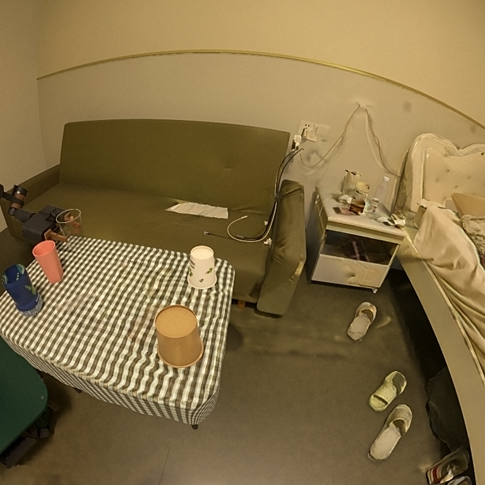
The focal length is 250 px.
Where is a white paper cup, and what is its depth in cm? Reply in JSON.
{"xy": [197, 280], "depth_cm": 56.8}
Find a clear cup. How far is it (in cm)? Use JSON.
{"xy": [71, 218], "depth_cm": 59.8}
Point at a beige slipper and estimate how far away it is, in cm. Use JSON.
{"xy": [360, 330], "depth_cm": 106.1}
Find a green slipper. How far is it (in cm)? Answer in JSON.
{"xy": [387, 393], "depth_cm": 77.5}
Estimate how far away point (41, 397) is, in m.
0.436
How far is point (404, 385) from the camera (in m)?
0.772
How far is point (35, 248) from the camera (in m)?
0.471
